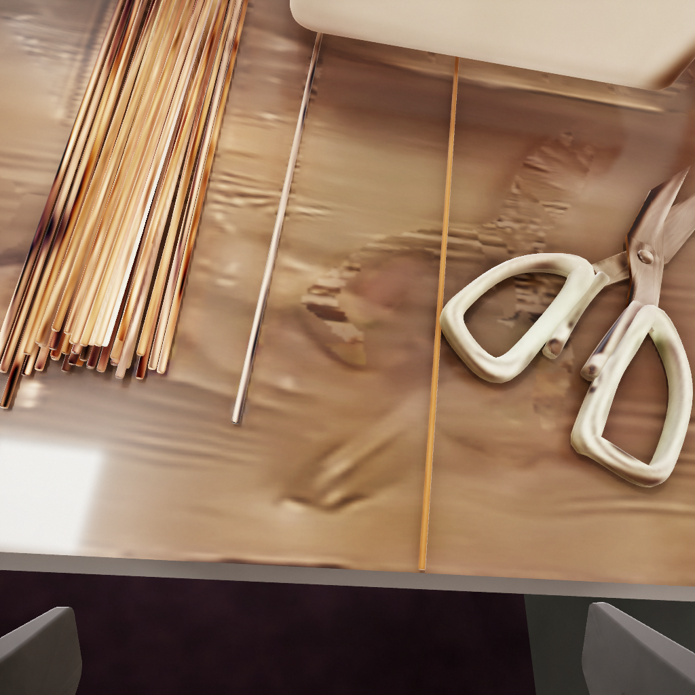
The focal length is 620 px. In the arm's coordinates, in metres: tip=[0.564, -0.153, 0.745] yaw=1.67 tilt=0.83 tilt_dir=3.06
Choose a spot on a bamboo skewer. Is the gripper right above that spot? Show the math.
Bamboo skewer: pixel (132, 242)
Spot straight below the gripper: (222, 686)
Error right in the image ≈ -0.061 m
Error up in the image ≈ 0.132 m
Image right, in the arm's axes = (cos(yaw), sin(yaw)) = (cos(1.67), sin(1.67)) = (-0.099, 0.995)
Image up, in the arm's axes = (-sin(yaw), cos(yaw)) = (-0.995, -0.099)
Move = error right × image right + error up × image up = -0.061 × (-0.099, 0.995) + 0.132 × (-0.995, -0.099) = (-0.125, -0.074) m
New position = tip + move = (0.564, -0.153) + (-0.125, -0.074) = (0.439, -0.227) m
Length of the move = √((-0.125)² + (-0.074)²) = 0.145 m
Lined up (within 0.02 m)? 0.145 ≥ 0.02, so no
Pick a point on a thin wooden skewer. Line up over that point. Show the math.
Thin wooden skewer: pixel (445, 231)
Spot straight below the gripper: (222, 686)
Error right in the image ≈ 0.061 m
Error up in the image ≈ 0.163 m
Image right, in the arm's axes = (cos(yaw), sin(yaw)) = (cos(1.67), sin(1.67)) = (-0.099, 0.995)
Image up, in the arm's axes = (-sin(yaw), cos(yaw)) = (-0.995, -0.099)
Move = error right × image right + error up × image up = 0.061 × (-0.099, 0.995) + 0.163 × (-0.995, -0.099) = (-0.168, 0.045) m
New position = tip + move = (0.564, -0.153) + (-0.168, 0.045) = (0.396, -0.108) m
Length of the move = √((-0.168)² + 0.045²) = 0.174 m
Lined up to begin with (within 0.02 m)? 0.174 ≥ 0.02, so no
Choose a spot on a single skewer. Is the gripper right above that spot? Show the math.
Single skewer: pixel (246, 368)
Spot straight below the gripper: (222, 686)
Error right in the image ≈ -0.017 m (measured in the arm's xy plane; from this camera angle, the point appears right of the landing spot)
Error up in the image ≈ 0.089 m
Image right, in the arm's axes = (cos(yaw), sin(yaw)) = (cos(1.67), sin(1.67)) = (-0.099, 0.995)
Image up, in the arm's axes = (-sin(yaw), cos(yaw)) = (-0.995, -0.099)
Move = error right × image right + error up × image up = -0.017 × (-0.099, 0.995) + 0.089 × (-0.995, -0.099) = (-0.087, -0.026) m
New position = tip + move = (0.564, -0.153) + (-0.087, -0.026) = (0.477, -0.179) m
Length of the move = √((-0.087)² + (-0.026)²) = 0.091 m
Lined up (within 0.02 m)? 0.091 ≥ 0.02, so no
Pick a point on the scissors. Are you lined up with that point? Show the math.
Scissors: pixel (668, 224)
Spot straight below the gripper: (222, 686)
Error right in the image ≈ 0.174 m
Error up in the image ≈ 0.184 m
Image right, in the arm's axes = (cos(yaw), sin(yaw)) = (cos(1.67), sin(1.67)) = (-0.099, 0.995)
Image up, in the arm's axes = (-sin(yaw), cos(yaw)) = (-0.995, -0.099)
Move = error right × image right + error up × image up = 0.174 × (-0.099, 0.995) + 0.184 × (-0.995, -0.099) = (-0.200, 0.155) m
New position = tip + move = (0.564, -0.153) + (-0.200, 0.155) = (0.364, 0.002) m
Length of the move = √((-0.200)² + 0.155²) = 0.253 m
Lined up (within 0.02 m)? 0.253 ≥ 0.02, so no
